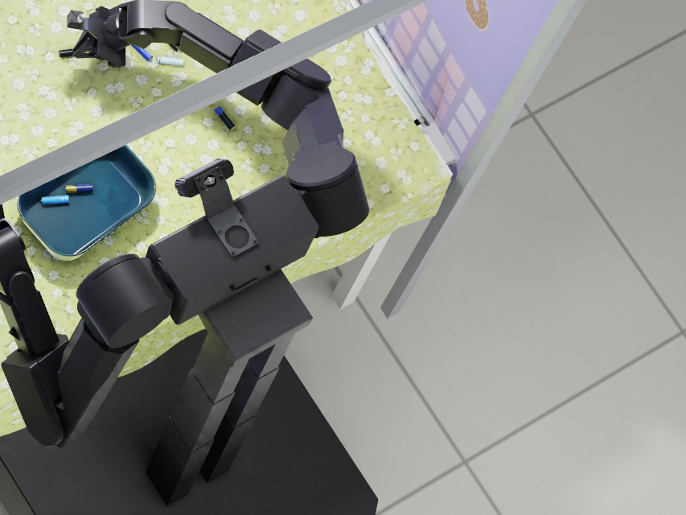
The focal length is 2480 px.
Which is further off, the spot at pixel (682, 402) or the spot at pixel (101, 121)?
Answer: spot at pixel (682, 402)
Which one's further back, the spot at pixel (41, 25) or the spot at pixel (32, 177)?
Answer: spot at pixel (41, 25)
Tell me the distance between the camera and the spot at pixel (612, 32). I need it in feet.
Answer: 18.8
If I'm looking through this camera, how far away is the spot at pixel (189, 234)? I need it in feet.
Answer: 13.1
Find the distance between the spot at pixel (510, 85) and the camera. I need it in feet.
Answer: 14.3
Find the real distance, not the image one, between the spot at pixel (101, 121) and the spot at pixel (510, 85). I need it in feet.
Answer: 2.5
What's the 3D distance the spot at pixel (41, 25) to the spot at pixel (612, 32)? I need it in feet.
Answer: 5.3
